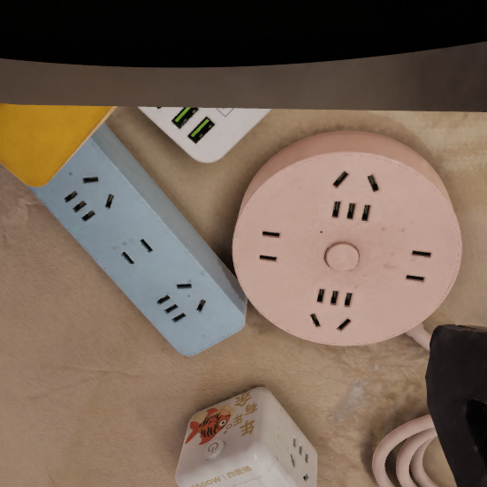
Check whether the width of the pink round power strip seen at (361, 258) is under 2in.
Answer: no
Estimate the true distance between the light blue power strip seen at (114, 202) and the pink round power strip seen at (361, 258). (Unit: inches) Number only.
Answer: 4.6
